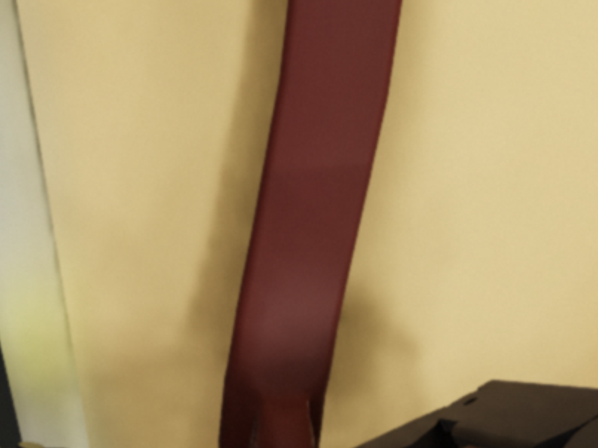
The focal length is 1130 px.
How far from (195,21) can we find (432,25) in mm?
37

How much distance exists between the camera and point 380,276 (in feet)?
0.646

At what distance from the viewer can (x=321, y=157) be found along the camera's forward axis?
0.169m

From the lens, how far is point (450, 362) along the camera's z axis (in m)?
0.206

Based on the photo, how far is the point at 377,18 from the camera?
16.3 cm

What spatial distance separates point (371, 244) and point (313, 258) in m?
0.022

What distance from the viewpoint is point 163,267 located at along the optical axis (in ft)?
0.626

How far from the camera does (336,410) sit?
0.678 feet

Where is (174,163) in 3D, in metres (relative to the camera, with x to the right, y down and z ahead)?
(-0.020, -0.010, 0.184)

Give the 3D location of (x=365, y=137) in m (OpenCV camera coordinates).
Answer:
(0.010, -0.013, 0.168)

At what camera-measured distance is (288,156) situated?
0.552ft

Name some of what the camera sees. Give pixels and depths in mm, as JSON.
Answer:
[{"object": "long maroon strap", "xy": [336, 36], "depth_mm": 163}]

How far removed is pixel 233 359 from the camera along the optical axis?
0.174 m
